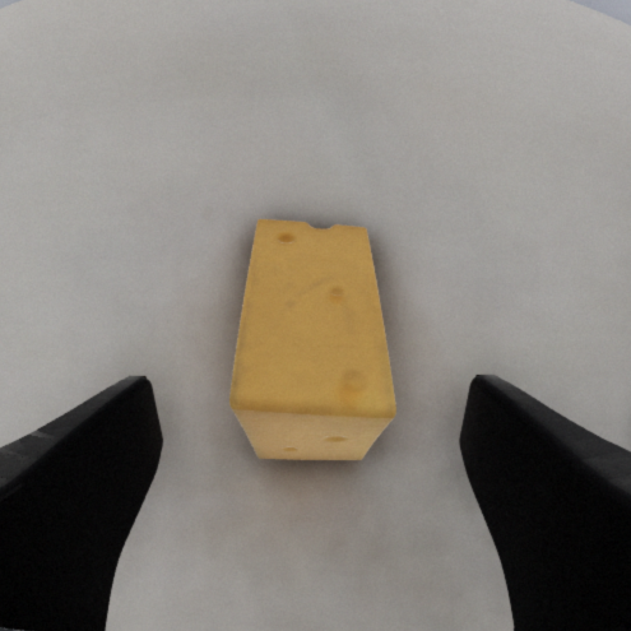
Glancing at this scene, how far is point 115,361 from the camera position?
12.8 cm

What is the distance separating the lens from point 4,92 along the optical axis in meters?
0.142

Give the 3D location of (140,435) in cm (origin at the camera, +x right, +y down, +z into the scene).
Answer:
(-3.8, 2.6, 8.4)

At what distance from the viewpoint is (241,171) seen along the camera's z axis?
13.5cm

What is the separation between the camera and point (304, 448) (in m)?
0.110

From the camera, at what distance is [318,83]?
14.0cm

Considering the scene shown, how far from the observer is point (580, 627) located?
3.9cm

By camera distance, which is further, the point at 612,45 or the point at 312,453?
the point at 612,45

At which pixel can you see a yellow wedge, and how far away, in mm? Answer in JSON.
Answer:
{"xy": [325, 332], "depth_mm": 95}

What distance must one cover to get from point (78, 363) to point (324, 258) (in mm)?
90

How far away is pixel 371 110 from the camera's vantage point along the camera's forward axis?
0.454 feet

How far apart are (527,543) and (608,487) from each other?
26 mm

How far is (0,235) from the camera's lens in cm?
13.4

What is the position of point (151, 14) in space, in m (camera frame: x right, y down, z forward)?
(-0.073, -0.136, 0.146)

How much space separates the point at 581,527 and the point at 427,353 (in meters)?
0.085

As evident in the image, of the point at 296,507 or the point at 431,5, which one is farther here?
the point at 431,5

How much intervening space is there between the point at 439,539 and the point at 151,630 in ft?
0.361

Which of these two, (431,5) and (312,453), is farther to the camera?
(431,5)
